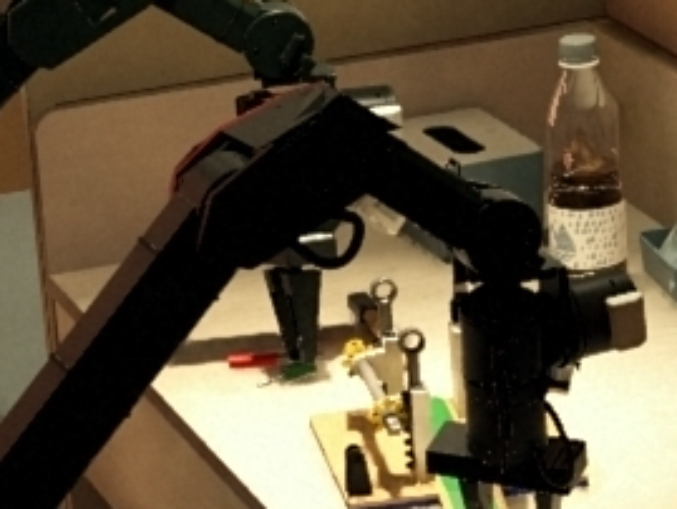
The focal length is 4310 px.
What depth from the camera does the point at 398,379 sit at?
3.339 metres

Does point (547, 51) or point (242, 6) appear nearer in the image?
point (242, 6)

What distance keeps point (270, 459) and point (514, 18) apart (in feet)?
2.337

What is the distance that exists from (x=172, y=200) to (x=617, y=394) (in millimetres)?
679

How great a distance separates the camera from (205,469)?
341.3 centimetres

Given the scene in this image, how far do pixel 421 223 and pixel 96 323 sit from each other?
23.0cm

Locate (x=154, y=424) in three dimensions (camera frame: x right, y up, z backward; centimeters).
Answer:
(-15.1, -14.0, -354.5)

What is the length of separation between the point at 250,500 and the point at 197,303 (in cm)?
47.8

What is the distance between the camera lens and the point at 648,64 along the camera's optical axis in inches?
149.15

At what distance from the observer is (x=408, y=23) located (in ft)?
12.707

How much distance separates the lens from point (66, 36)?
3387 millimetres

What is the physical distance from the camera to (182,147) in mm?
3815

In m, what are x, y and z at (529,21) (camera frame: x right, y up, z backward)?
(0.173, 0.211, -3.911)

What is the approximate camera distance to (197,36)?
12.500 ft

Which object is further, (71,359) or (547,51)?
(547,51)

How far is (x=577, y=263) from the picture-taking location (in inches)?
141.40

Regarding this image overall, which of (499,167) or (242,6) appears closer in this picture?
(242,6)
